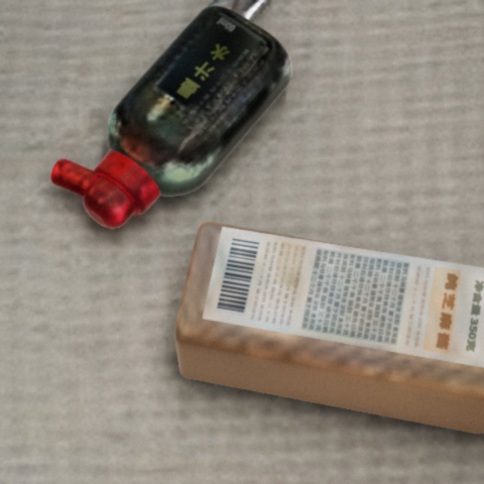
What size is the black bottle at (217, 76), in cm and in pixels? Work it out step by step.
Physical size ~ 8.2 cm
Edge pixels: (141, 166), (261, 27)
Size in pixels = sqrt((261 - 141)**2 + (166 - 27)**2) = 184 px
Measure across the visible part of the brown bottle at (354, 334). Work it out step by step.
Physical size ~ 6.8 cm
Edge pixels: (342, 408), (369, 249)
Size in pixels = sqrt((369 - 342)**2 + (408 - 249)**2) = 161 px
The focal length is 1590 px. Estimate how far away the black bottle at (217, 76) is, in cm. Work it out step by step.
Depth = focal length * physical size / size in pixels = 1590 * 8.2 / 184 = 70.9 cm
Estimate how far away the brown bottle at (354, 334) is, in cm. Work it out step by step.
Depth = focal length * physical size / size in pixels = 1590 * 6.8 / 161 = 67.2 cm
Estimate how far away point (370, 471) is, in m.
0.639
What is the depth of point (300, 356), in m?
0.607
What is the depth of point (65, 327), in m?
0.674
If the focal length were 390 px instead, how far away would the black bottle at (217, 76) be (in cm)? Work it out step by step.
Depth = focal length * physical size / size in pixels = 390 * 8.2 / 184 = 17.4 cm
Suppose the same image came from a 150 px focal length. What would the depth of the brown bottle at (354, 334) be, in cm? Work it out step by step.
Depth = focal length * physical size / size in pixels = 150 * 6.8 / 161 = 6.3 cm
